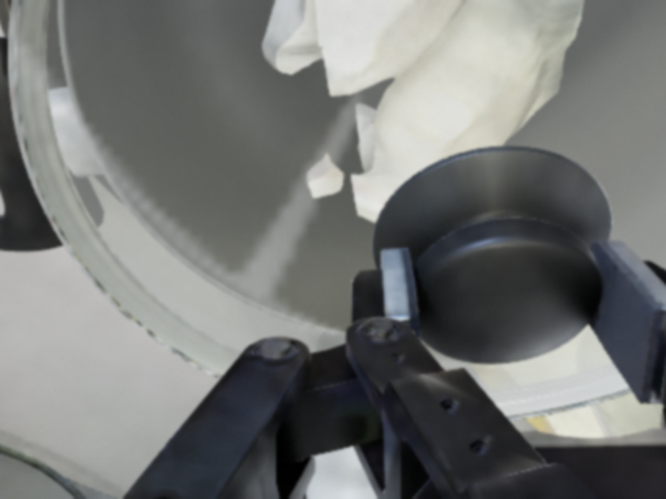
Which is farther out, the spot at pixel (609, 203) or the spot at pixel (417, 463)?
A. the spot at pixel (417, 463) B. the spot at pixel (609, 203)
B

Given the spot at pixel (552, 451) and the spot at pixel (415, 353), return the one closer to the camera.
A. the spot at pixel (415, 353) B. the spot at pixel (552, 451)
B

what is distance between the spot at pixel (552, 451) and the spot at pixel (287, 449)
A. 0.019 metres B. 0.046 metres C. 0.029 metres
B

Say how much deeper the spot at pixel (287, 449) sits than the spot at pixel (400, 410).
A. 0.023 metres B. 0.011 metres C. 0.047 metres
A

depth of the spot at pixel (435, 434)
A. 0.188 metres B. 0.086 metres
B

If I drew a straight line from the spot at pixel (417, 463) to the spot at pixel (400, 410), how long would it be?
0.010 metres

